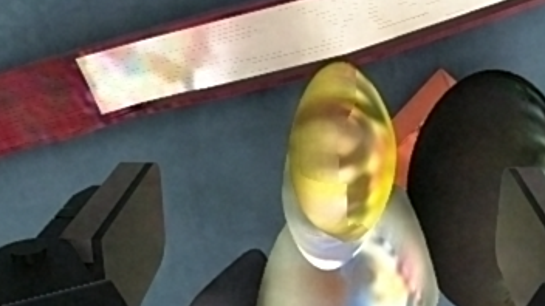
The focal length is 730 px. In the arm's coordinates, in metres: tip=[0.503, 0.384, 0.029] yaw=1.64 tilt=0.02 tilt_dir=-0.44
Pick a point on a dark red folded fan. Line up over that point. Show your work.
Dark red folded fan: pixel (51, 105)
Spot straight below the gripper: (333, 189)
Error right in the picture ≈ -0.115 m
Error up in the picture ≈ -0.025 m, after correcting for the viewing angle (in raw pixels, the point is above the landing spot)
Picture right, in the arm's axes = (cos(yaw), sin(yaw)) = (cos(1.64), sin(1.64)) = (-0.069, 0.998)
Picture up, in the arm's axes = (-sin(yaw), cos(yaw)) = (-0.998, -0.069)
Move = error right × picture right + error up × picture up = -0.115 × (-0.069, 0.998) + (-0.025) × (-0.998, -0.069) = (0.033, -0.113) m
New position = tip + move = (0.503, 0.384) + (0.033, -0.113) = (0.536, 0.271) m
Length of the move = √(0.033² + (-0.113)²) = 0.118 m
Already lined up (within 0.02 m)? 0.118 ≥ 0.02, so no
